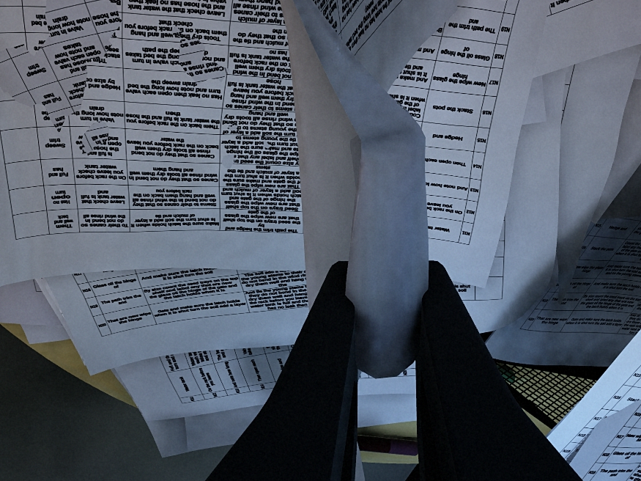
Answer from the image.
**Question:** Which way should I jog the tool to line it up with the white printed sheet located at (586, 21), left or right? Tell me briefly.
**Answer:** Right, judging by the image.

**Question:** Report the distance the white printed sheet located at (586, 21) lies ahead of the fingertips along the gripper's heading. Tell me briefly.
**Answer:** 26.0cm forward.

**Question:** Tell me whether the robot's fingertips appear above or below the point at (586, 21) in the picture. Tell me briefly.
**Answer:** In the picture, the robot's fingertips are below the point at (586, 21).

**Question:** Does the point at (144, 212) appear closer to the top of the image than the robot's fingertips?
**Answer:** Yes.

